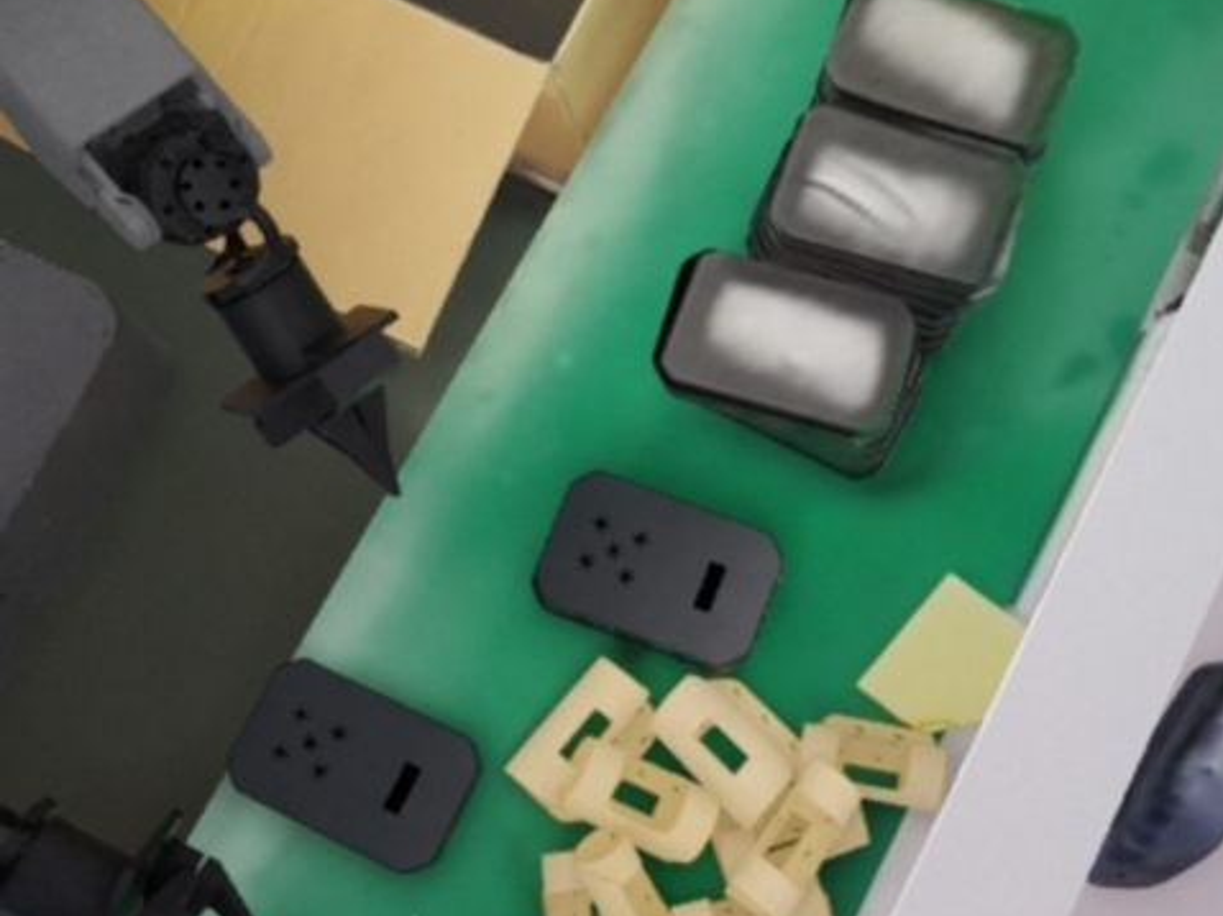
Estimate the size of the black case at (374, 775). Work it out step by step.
Real size ≈ 14.9 cm
Edges: (250, 713), (460, 818)
Size in pixels = sqrt((460 - 250)^2 + (818 - 713)^2) = 235 px
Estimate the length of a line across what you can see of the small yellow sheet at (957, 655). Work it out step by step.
Real size ≈ 9.7 cm
Edges: (901, 723), (998, 606)
Size in pixels = sqrt((998 - 901)^2 + (723 - 606)^2) = 152 px
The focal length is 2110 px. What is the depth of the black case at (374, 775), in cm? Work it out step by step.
Depth = focal length * real size / size in pixels = 2110 * 14.9 / 235 = 133.8 cm
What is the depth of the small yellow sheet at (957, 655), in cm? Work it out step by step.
Depth = focal length * real size / size in pixels = 2110 * 9.7 / 152 = 134.7 cm
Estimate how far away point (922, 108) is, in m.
1.288
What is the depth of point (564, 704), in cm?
131.4
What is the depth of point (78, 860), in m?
1.132
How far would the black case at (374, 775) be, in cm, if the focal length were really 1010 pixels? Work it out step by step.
Depth = focal length * real size / size in pixels = 1010 * 14.9 / 235 = 64.0 cm
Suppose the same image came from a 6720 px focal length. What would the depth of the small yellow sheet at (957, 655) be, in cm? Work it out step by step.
Depth = focal length * real size / size in pixels = 6720 * 9.7 / 152 = 428.8 cm
